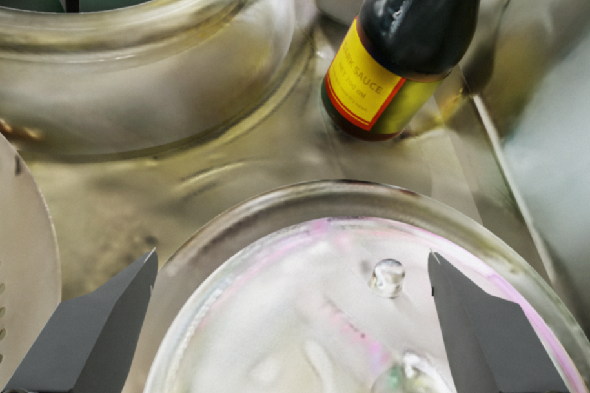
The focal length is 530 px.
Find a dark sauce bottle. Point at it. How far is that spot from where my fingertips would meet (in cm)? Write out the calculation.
Where the fingertips would meet: at (291, 246), depth ≈ 15.5 cm
Dark sauce bottle: at (399, 51), depth ≈ 39.0 cm
Forward = object depth - fingertip depth = 39.0 - 15.5 = 23.5 cm
Right of the fingertips ≈ 7.6 cm
Down from the fingertips ≈ -12.2 cm
Distance = √(forward² + right² + down²) = √(23.5² + 7.6² + (-12.2)²) = 27.5 cm
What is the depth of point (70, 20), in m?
0.35
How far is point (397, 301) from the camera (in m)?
0.30
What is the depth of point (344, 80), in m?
0.44
